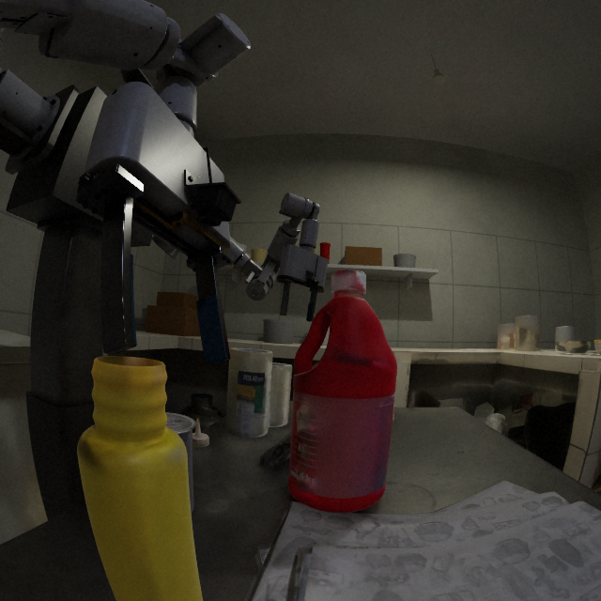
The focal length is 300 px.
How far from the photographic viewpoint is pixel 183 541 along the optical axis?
0.10m

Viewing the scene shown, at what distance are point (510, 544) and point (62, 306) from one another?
710mm

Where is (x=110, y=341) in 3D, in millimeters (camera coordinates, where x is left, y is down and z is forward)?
(96, 21, 129)

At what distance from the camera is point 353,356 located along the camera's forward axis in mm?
318

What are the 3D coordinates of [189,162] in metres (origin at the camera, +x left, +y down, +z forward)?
(0.091, -0.113, 0.215)

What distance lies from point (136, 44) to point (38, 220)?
469 millimetres

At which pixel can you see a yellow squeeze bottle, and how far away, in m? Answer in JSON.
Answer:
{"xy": [142, 562], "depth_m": 0.083}

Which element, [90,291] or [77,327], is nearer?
[77,327]

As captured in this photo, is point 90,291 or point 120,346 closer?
point 120,346

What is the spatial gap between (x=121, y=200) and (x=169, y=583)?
209 mm

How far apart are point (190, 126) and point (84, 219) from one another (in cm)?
33.9

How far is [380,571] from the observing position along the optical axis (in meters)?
0.18

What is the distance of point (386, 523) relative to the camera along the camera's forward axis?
26.9 centimetres

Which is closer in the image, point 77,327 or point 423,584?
point 423,584

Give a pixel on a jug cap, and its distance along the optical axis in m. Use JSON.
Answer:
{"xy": [344, 280], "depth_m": 0.374}

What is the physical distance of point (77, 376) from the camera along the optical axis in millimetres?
427

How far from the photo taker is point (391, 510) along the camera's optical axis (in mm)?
301

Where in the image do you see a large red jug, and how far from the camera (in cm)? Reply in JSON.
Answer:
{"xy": [362, 416], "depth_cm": 30.7}

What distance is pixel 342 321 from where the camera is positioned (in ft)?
1.13

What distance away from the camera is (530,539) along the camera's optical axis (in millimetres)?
173
